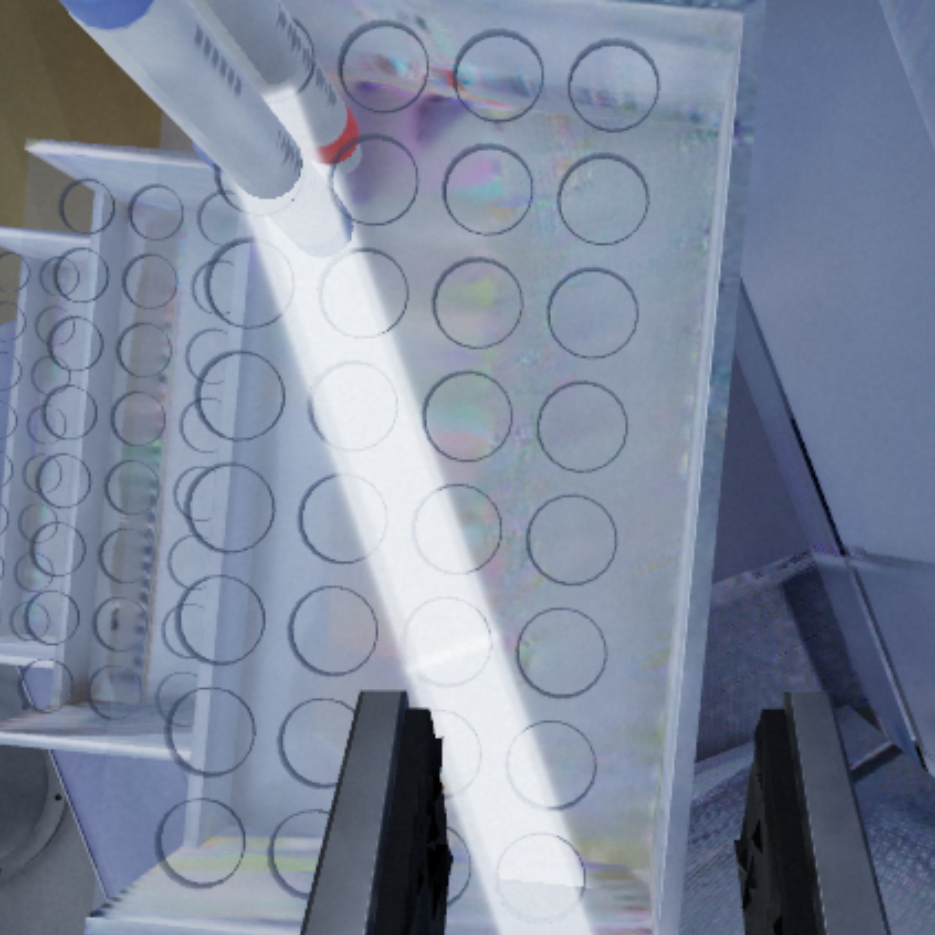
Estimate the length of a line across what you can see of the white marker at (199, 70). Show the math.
Physical size ≈ 1.0 cm
Edge pixels: (162, 108), (225, 46)
Size in pixels = √((225 - 162)² + (108 - 46)²) = 88 px
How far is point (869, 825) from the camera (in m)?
0.330
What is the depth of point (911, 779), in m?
0.356
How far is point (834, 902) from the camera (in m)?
0.093
